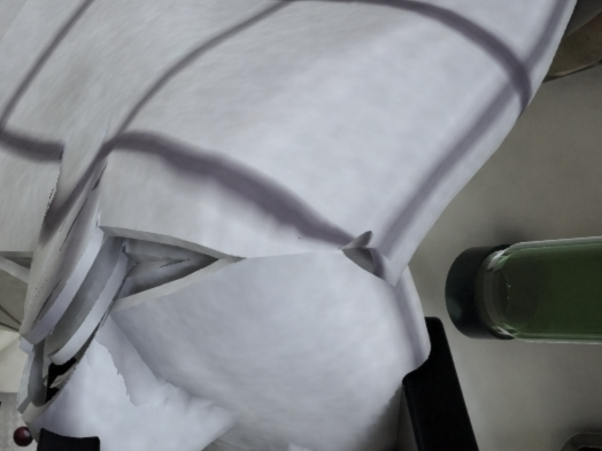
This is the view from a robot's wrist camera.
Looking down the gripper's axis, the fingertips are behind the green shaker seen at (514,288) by 20.2 cm.
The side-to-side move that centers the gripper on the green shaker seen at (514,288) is 13.4 cm to the right.
